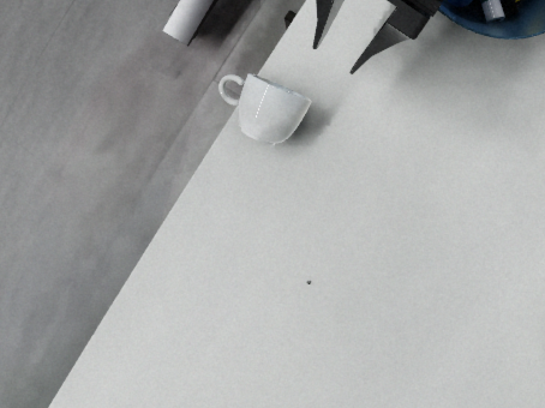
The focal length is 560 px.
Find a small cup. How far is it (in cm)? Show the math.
Pixel: (270, 108)
Opposite edges: (218, 87), (297, 126)
Apparent size = sqrt((297 - 218)**2 + (126 - 87)**2) = 88 px
Real size ~ 7.7 cm
Depth = focal length * real size / apparent size = 560 * 7.7 / 88 = 49.0 cm
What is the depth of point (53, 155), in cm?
145.4
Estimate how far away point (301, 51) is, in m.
0.503
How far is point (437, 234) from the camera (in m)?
0.489
